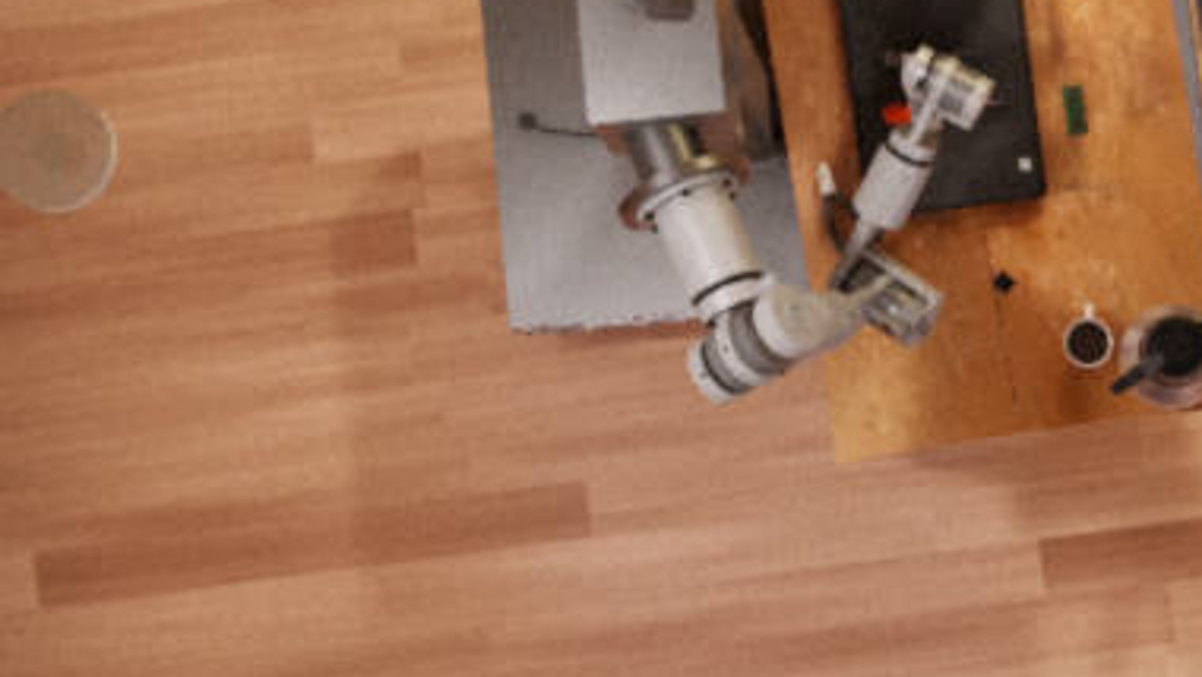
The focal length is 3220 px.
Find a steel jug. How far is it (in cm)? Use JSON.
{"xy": [1143, 384], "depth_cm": 431.2}
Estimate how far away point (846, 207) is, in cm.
446.1
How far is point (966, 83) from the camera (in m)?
4.043
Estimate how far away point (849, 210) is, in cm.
446.0
